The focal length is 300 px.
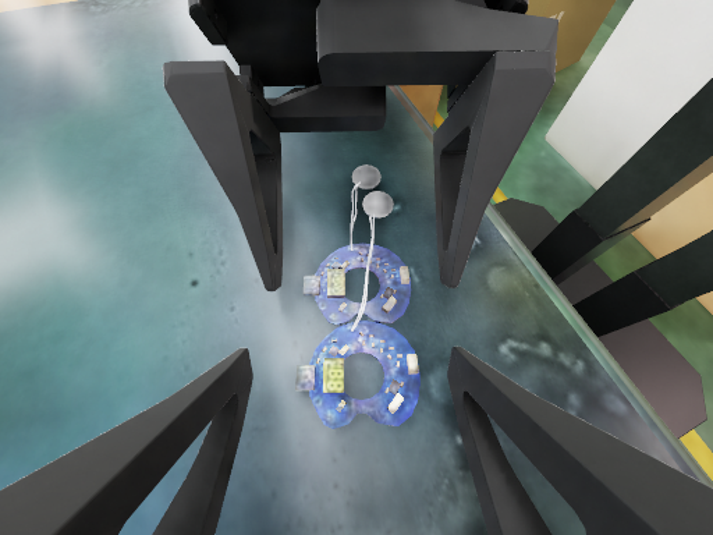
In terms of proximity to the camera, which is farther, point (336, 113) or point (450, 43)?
point (336, 113)

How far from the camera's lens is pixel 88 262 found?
16.0cm

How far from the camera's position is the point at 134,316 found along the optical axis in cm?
14.6

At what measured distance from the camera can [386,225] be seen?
17.2cm

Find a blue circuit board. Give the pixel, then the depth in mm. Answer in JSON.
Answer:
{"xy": [401, 385], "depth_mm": 130}

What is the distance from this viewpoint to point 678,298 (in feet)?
1.02

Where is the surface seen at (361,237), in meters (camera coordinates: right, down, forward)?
(0.003, -0.017, 0.168)

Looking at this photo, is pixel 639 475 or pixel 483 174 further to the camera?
pixel 483 174

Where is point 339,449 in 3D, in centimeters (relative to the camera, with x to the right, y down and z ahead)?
(-0.7, 7.2, 12.1)

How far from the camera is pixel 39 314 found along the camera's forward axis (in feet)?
0.48

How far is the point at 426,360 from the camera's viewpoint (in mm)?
138

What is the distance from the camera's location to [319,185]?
18.6cm

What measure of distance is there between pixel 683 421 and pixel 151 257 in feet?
2.96

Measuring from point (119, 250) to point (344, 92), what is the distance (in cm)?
14.3

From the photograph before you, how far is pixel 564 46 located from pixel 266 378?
1.95m

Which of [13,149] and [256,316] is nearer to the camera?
[256,316]

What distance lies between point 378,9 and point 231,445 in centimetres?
13.4

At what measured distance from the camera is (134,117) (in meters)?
0.21
